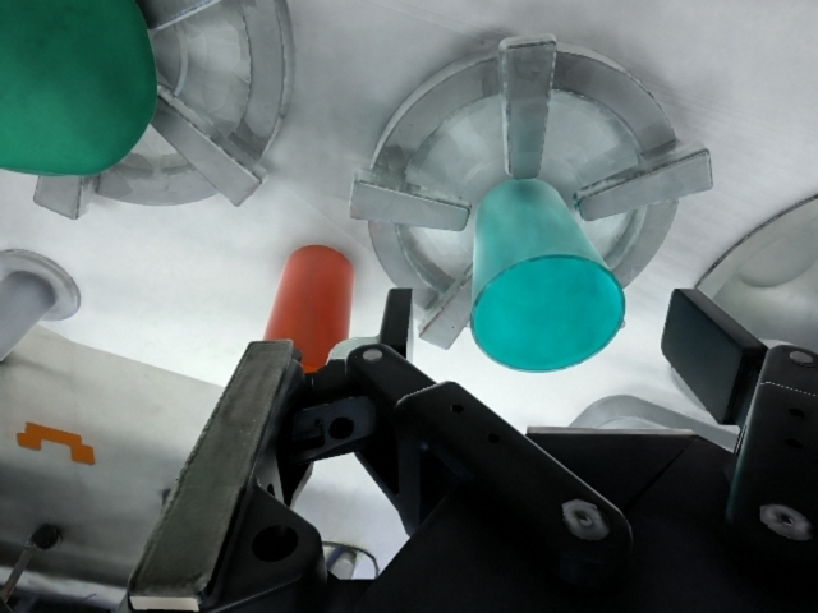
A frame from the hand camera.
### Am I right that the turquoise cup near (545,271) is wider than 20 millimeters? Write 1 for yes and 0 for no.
1

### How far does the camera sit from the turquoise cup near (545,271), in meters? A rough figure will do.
Roughly 0.21 meters.

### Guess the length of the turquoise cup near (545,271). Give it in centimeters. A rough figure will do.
Somewhere around 7 centimeters.

